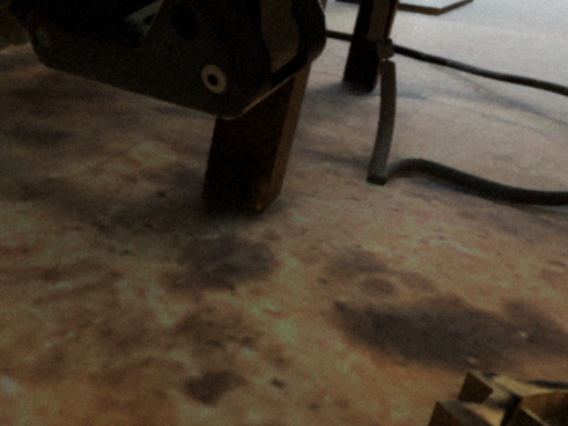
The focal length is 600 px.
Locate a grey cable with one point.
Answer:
(380, 177)

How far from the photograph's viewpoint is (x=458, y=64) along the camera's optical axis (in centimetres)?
63.0

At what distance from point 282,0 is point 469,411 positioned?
0.107 meters

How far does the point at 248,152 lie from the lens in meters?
0.257

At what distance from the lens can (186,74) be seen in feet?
0.335

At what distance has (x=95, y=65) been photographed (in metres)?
0.116

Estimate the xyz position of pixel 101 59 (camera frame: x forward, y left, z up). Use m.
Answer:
(0.114, 0.036, 0.030)

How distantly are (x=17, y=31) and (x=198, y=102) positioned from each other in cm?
6.2

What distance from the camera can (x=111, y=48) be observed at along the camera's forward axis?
0.110 m

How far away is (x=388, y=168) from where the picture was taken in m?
0.327

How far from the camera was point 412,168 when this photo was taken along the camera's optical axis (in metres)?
0.340

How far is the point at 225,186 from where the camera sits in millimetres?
263

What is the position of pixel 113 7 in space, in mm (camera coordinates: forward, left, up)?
(128, 38, 45)
